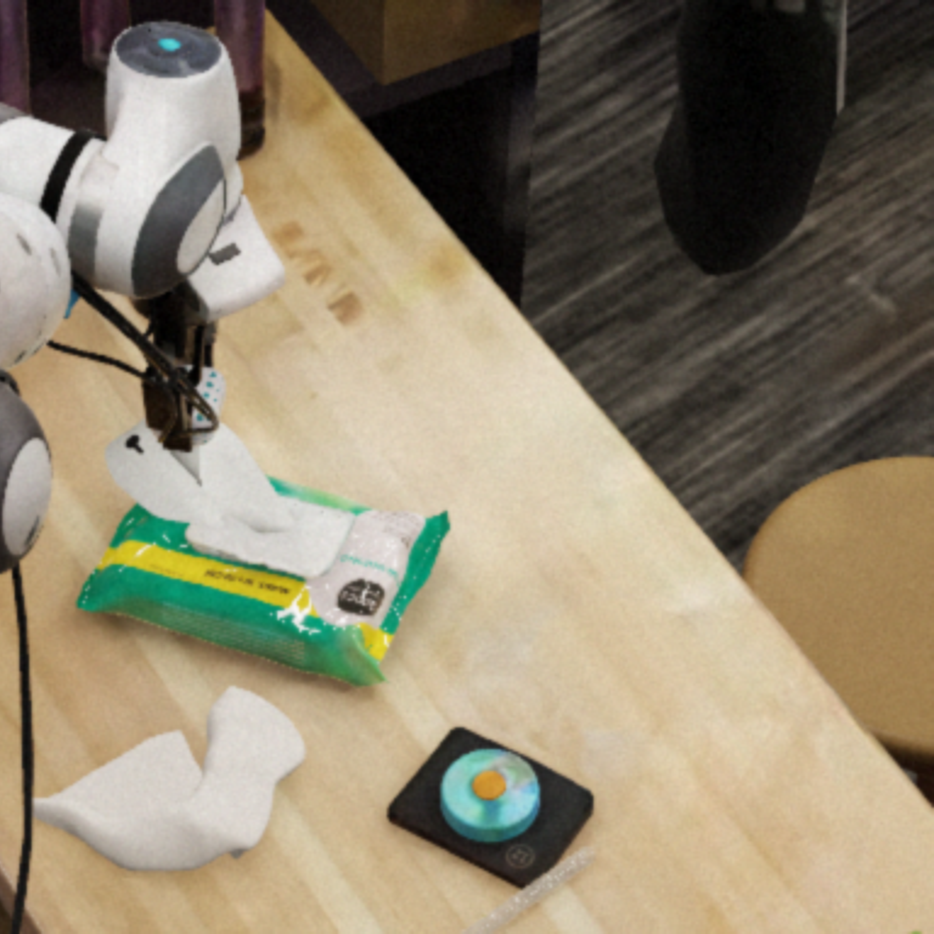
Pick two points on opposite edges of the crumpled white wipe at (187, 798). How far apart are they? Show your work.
Actual size ~ 16.8 cm
Edge pixels: (97, 851), (299, 734)
Size in pixels = sqrt((299 - 97)**2 + (851 - 734)**2) = 233 px
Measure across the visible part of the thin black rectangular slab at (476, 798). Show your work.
Actual size ~ 12.2 cm
Edge pixels: (418, 768), (569, 846)
Size in pixels = sqrt((569 - 418)**2 + (846 - 768)**2) = 170 px
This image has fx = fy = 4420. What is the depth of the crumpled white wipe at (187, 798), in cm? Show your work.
Depth = focal length * actual size / size in pixels = 4420 * 16.8 / 233 = 318.7 cm
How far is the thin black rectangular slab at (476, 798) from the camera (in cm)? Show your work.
Depth = focal length * actual size / size in pixels = 4420 * 12.2 / 170 = 317.2 cm
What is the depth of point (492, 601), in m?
3.23
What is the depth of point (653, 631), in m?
3.22
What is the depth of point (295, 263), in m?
3.48
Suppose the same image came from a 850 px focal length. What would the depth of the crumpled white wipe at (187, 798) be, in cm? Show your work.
Depth = focal length * actual size / size in pixels = 850 * 16.8 / 233 = 61.3 cm
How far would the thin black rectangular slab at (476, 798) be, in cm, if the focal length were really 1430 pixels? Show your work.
Depth = focal length * actual size / size in pixels = 1430 * 12.2 / 170 = 102.6 cm
